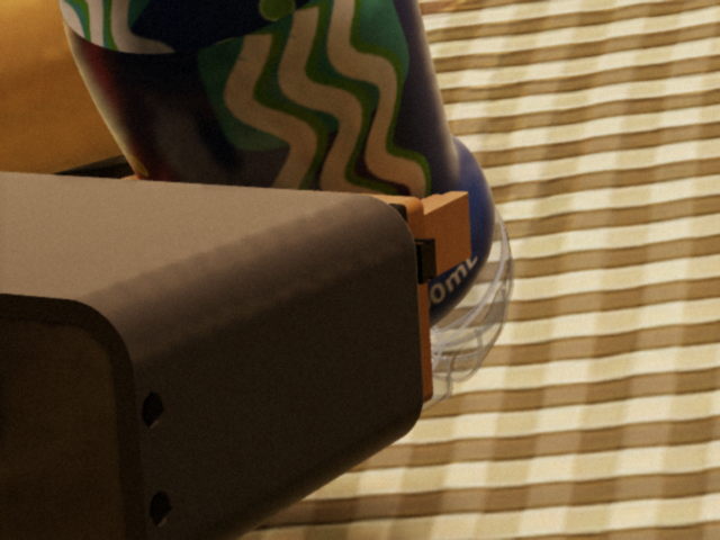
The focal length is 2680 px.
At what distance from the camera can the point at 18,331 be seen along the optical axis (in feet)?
1.294

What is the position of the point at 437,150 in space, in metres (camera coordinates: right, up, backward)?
(0.016, 0.024, -0.541)

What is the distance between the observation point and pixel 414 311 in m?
0.459

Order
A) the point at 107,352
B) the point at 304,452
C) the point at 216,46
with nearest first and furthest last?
the point at 107,352, the point at 304,452, the point at 216,46

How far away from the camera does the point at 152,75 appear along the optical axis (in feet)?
1.652

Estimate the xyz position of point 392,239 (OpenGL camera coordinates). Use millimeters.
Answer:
(5, 5, -452)

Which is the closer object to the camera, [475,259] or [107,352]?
[107,352]

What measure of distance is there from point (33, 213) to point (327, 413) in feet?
0.211

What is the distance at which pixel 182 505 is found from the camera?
0.399 meters

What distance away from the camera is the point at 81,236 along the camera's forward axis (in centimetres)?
43.4

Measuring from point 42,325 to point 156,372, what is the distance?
0.060 ft

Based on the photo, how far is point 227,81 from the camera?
501mm

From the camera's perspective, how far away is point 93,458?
39.3cm

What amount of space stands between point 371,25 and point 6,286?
133 millimetres

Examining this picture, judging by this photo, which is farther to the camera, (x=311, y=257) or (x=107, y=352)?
(x=311, y=257)

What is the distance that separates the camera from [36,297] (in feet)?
1.284

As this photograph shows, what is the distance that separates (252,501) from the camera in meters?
0.416

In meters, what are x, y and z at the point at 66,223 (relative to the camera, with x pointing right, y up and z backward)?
(-0.049, 0.008, -0.446)

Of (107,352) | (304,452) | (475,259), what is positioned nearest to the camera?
(107,352)

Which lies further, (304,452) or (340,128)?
(340,128)

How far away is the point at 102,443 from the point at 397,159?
0.500 feet

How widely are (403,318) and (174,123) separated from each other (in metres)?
0.078
